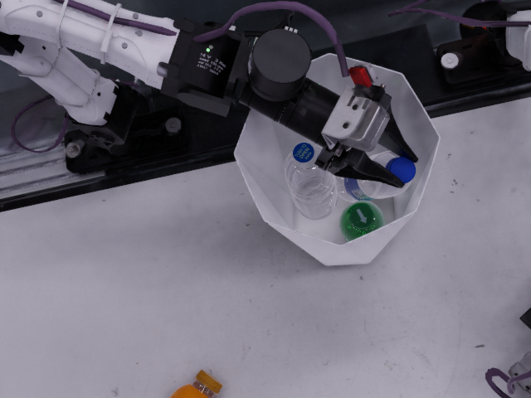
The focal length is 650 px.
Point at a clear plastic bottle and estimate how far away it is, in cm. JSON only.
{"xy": [305, 184], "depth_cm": 82.9}
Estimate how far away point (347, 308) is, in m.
0.945
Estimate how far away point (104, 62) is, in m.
0.683
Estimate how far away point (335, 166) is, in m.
0.695
